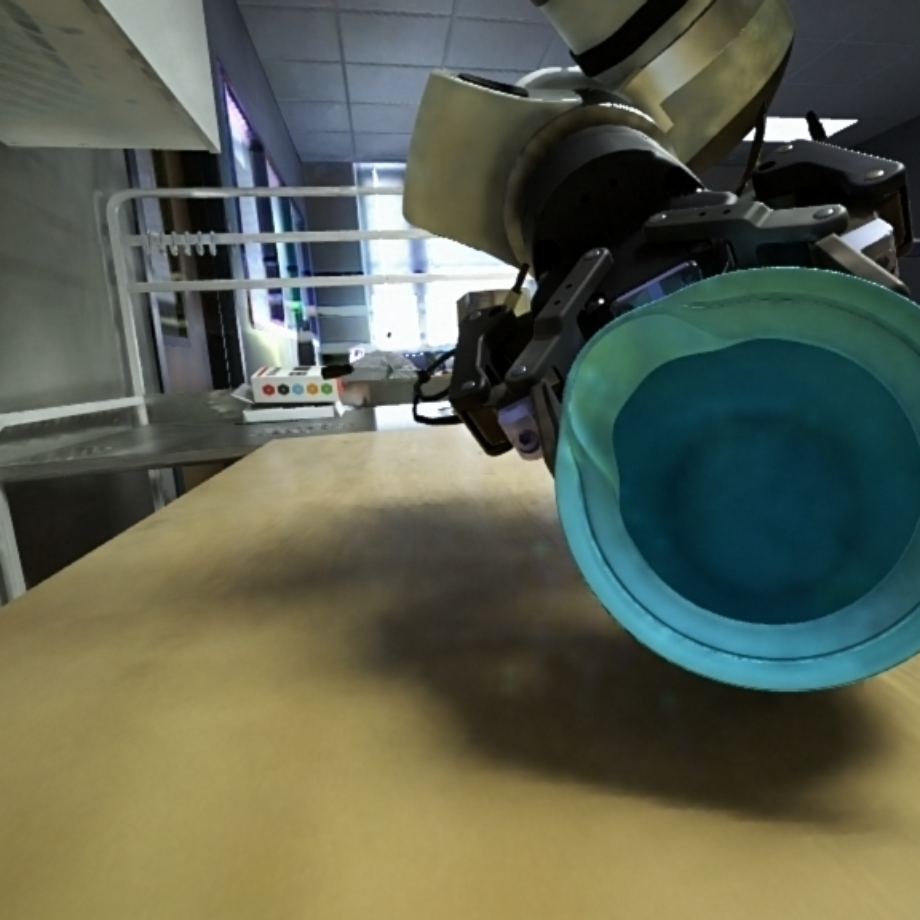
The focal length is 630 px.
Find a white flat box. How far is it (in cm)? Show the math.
Pixel: (262, 409)
Edge pixels: (243, 412), (343, 406)
Span in pixels = sqrt((343 - 243)**2 + (412 - 406)**2) = 100 px
True span ~ 19.3 cm
Depth = focal length * true span / span in pixels = 630 * 19.3 / 100 = 121.6 cm
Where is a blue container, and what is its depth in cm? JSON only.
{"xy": [848, 518], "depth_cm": 20.7}
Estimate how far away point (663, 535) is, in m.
0.221
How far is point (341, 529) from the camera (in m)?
0.394
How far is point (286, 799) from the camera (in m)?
0.151
